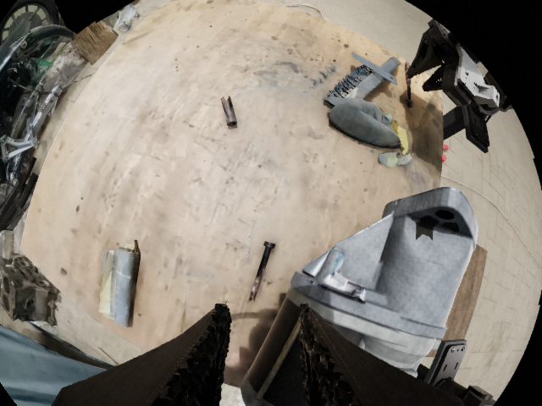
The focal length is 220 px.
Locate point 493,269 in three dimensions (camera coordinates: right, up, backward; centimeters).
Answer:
(131.0, -39.2, -81.0)

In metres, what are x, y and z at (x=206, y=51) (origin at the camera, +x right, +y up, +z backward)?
(-0.106, 0.248, -0.296)

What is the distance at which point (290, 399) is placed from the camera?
0.145m

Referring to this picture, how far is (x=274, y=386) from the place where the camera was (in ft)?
0.504

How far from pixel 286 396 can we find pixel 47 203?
41.6cm

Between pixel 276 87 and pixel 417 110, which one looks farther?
pixel 417 110

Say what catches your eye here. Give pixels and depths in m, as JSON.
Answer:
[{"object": "large grey wire brush", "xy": [361, 85], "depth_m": 0.279}, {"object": "crumpled dark grey fabric", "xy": [367, 117], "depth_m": 0.254}, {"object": "engine block", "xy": [37, 288], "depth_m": 0.510}]

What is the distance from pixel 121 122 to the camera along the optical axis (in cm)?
26.4

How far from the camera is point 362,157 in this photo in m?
0.287

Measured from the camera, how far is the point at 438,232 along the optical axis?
0.500ft

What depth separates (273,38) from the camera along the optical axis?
31.3cm

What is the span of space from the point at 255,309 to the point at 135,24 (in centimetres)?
153.9

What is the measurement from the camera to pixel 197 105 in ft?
0.911

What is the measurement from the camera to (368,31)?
98.0 cm

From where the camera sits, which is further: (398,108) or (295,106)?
(398,108)

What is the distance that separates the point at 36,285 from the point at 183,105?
99.2 centimetres

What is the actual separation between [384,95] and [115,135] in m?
0.429
